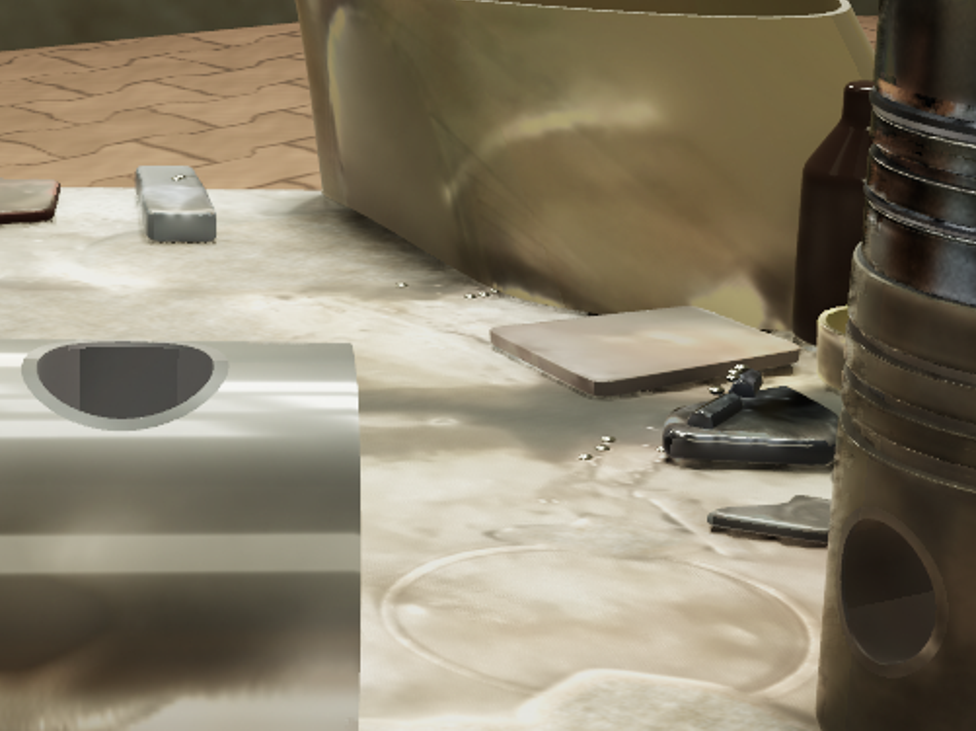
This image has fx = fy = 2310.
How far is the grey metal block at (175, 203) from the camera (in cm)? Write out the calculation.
True span ~ 3.3 cm
Opposite edges: (140, 203), (212, 203)
Span in the image = 212 - 140 = 72 px
Distance = focal length * true span / span in the image = 2310 * 3.3 / 72 = 105.9 cm
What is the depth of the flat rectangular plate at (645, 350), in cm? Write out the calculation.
True span ~ 10.1 cm
Opposite edges: (527, 363), (774, 337)
Span in the image = sqrt((774 - 527)**2 + (363 - 337)**2) = 248 px
Distance = focal length * true span / span in the image = 2310 * 10.1 / 248 = 94.1 cm
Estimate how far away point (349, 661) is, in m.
0.45
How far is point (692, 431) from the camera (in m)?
0.78
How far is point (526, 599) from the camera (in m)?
0.66
